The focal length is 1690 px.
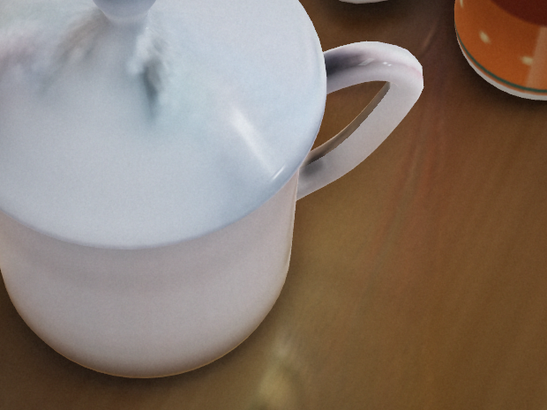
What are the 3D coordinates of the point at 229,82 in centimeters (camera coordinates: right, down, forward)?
(-1.0, -2.9, 40.2)

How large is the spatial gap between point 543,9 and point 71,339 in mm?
164

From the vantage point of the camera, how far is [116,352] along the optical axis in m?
0.46

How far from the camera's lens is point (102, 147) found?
1.291ft

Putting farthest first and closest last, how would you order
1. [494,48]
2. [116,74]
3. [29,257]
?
1. [494,48]
2. [29,257]
3. [116,74]

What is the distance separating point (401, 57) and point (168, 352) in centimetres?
10.1

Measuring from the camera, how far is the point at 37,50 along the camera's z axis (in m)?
0.40

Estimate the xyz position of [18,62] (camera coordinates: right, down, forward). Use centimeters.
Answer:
(-6.1, -3.4, 40.3)

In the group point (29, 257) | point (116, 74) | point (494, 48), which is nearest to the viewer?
point (116, 74)

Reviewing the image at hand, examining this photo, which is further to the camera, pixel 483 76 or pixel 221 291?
pixel 483 76

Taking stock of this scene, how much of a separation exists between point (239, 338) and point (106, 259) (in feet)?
0.24

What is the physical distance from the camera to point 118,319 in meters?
0.44

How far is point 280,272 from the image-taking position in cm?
47.1

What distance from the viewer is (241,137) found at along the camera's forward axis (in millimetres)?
401

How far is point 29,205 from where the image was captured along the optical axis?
39.7cm

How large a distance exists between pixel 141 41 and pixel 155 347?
97 millimetres

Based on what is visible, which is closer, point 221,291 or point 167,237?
point 167,237

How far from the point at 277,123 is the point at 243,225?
1.11 inches

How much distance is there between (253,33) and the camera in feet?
1.35

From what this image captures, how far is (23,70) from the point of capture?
15.80 inches

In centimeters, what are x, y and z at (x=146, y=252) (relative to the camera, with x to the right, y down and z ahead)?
(-3.1, 1.1, 40.8)

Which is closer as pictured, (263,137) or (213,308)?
(263,137)
